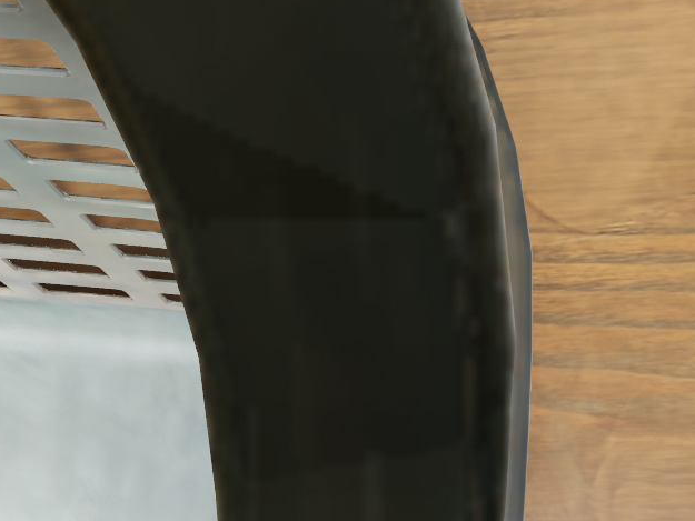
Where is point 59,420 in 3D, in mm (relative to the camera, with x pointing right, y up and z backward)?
(-85, -47, -384)

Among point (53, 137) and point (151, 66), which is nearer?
point (151, 66)

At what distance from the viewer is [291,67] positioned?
0.198 feet

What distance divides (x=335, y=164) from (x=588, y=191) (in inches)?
13.87

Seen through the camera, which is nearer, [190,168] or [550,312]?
[190,168]

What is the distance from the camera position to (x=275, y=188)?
0.063 meters

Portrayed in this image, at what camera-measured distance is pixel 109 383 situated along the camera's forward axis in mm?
384

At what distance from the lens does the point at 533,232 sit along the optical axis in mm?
405

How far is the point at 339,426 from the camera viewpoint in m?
0.067

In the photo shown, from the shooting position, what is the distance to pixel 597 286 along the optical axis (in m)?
0.400

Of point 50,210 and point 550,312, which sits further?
point 550,312

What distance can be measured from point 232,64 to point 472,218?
1.3cm

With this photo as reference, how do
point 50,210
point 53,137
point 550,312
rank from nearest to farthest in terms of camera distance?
point 53,137 < point 50,210 < point 550,312

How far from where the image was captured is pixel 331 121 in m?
0.061

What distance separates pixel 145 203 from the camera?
275 mm

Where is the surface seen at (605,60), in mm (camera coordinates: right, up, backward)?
(80, 62, -413)

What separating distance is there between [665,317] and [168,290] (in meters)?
0.151

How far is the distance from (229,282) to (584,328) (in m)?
0.343

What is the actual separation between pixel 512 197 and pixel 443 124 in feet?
0.230

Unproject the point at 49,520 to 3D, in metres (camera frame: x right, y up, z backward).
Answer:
(-0.087, -0.076, -0.378)

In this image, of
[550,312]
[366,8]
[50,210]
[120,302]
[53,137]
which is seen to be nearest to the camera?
[366,8]

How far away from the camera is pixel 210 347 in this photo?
6.7cm
